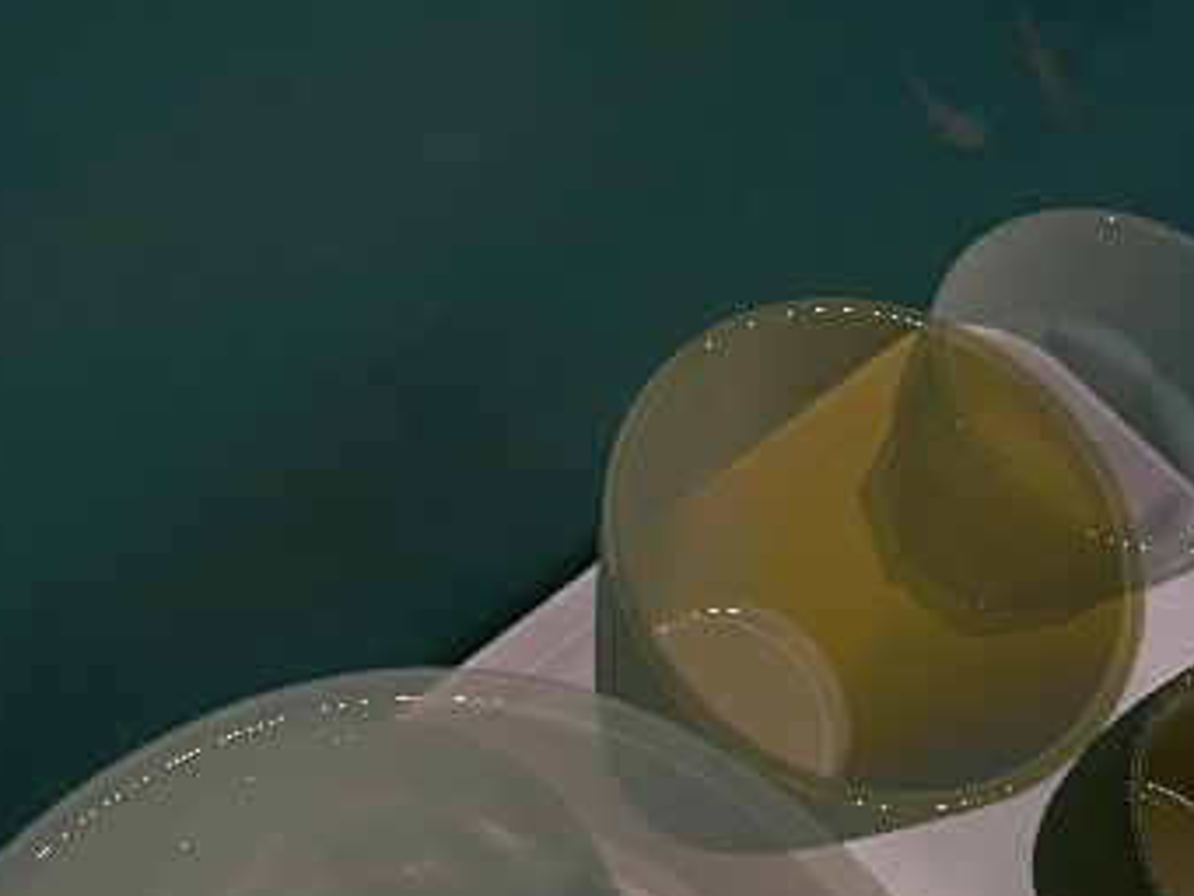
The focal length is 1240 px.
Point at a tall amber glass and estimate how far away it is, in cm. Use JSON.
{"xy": [821, 470], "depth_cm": 25.6}
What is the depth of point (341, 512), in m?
0.34
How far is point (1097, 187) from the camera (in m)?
0.41
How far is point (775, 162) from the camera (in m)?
0.41
